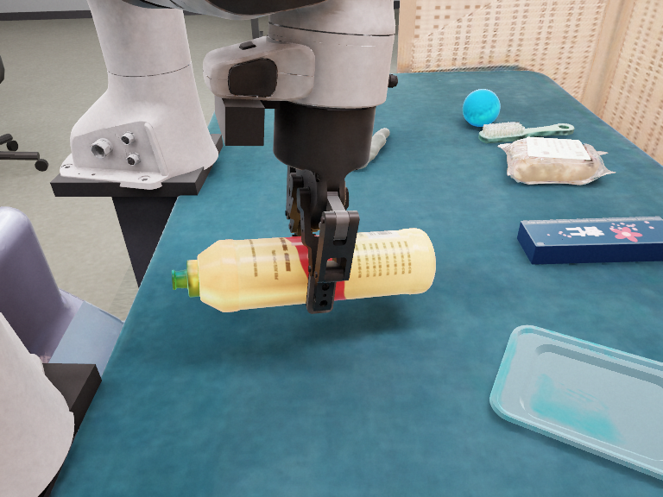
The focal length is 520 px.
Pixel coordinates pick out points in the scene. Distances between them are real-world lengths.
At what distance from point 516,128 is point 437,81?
334 mm

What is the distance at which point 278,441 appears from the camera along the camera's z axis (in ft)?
1.297

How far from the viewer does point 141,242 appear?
78.7cm

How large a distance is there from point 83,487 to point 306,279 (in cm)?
21.8

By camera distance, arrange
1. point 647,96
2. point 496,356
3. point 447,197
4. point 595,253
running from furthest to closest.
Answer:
point 647,96, point 447,197, point 595,253, point 496,356

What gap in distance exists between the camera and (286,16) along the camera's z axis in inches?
12.99

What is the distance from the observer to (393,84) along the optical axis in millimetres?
389

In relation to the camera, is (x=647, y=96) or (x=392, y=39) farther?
(x=647, y=96)

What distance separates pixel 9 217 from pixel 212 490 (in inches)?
18.14

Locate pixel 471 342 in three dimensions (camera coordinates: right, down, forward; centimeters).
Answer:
(12.9, 8.6, 47.7)

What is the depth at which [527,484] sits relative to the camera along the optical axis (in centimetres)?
36.3

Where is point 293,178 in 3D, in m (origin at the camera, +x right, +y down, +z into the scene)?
(-0.031, -0.057, 0.419)

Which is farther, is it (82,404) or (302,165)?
(82,404)

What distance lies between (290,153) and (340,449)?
0.729 feet

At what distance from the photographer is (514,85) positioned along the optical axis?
3.562 feet

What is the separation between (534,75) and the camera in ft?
3.746

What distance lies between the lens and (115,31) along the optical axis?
62.9 cm
